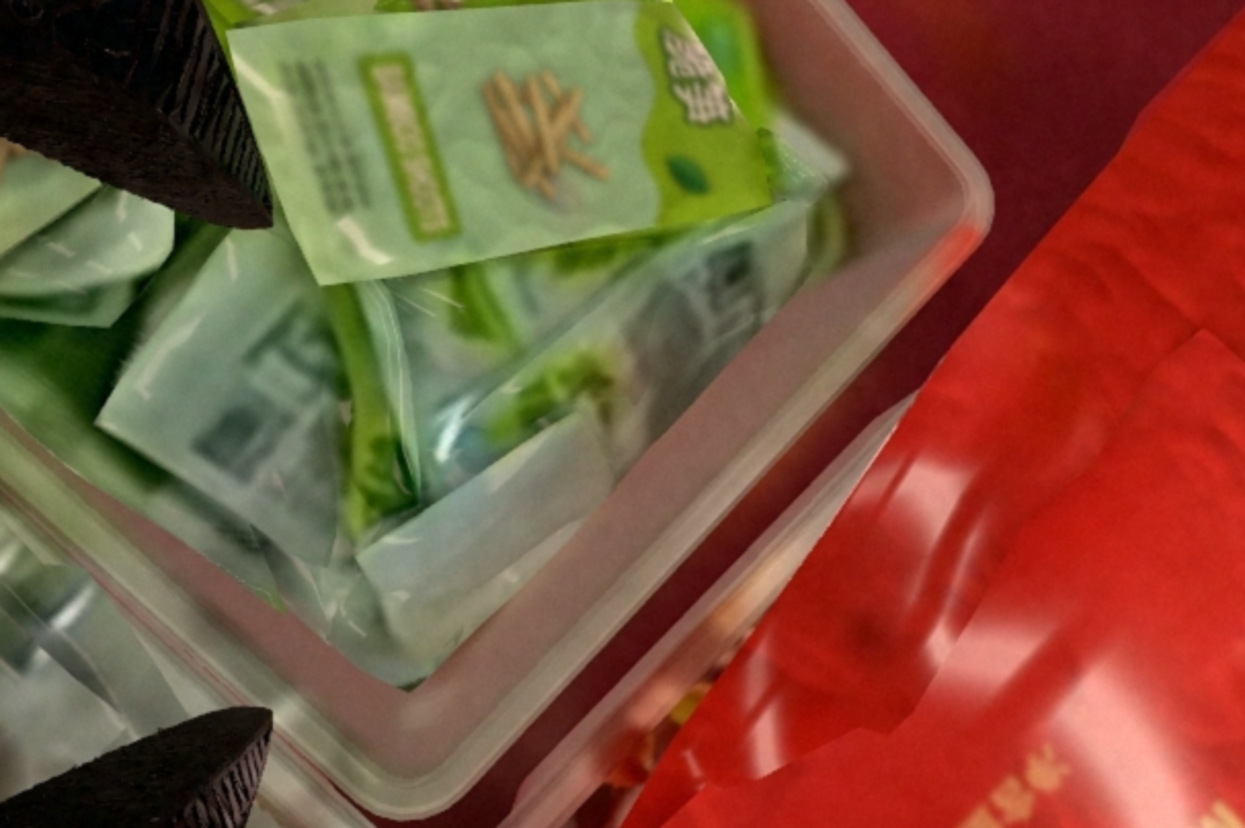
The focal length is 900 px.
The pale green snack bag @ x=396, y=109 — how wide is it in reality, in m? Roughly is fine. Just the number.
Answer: 0.08
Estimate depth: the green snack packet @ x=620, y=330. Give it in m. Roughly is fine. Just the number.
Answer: 0.33
